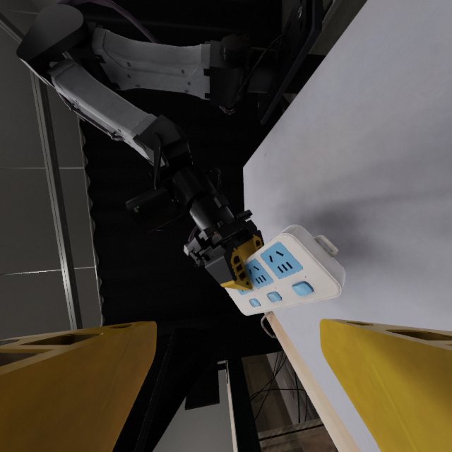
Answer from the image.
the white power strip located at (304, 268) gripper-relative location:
right: 7cm; up: 1cm; forward: 7cm
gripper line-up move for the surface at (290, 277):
right: 6cm; up: 0cm
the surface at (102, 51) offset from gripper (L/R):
left: 21cm
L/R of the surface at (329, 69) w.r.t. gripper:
right
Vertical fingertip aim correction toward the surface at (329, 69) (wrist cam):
up
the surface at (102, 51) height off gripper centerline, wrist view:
up: 35cm
